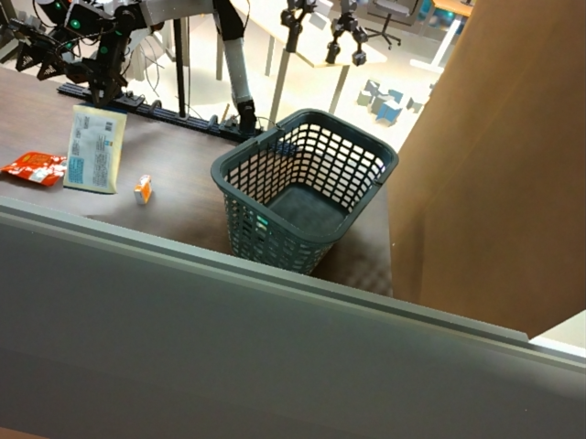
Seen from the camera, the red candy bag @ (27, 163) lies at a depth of 0.875 metres.
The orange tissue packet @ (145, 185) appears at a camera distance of 0.863 metres.
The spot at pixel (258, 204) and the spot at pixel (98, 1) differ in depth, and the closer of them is the spot at pixel (258, 204).
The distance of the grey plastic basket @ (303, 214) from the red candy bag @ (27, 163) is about 0.790 metres.
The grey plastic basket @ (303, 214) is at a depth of 0.945 metres.
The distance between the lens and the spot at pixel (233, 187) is 0.598 metres.
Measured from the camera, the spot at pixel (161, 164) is 1.005 metres away.
